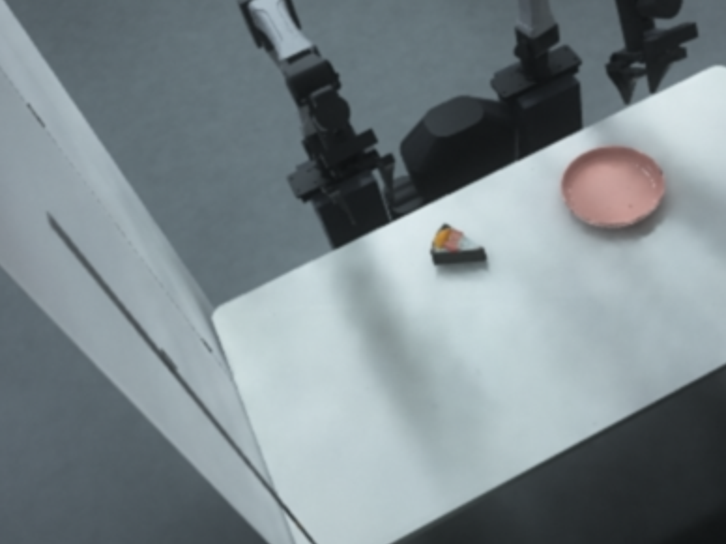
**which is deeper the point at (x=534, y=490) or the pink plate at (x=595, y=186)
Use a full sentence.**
In this photo, of the point at (x=534, y=490) and the pink plate at (x=595, y=186), the more distant one is the point at (x=534, y=490).

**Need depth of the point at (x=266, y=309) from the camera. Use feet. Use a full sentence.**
The distance between the lens and the point at (x=266, y=309) is 5.8 feet.

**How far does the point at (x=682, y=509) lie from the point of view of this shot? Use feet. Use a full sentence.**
The estimated depth of the point at (x=682, y=509) from the camera is 6.9 feet.

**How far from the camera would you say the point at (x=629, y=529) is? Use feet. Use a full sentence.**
From the lens, the point at (x=629, y=529) is about 6.9 feet away.

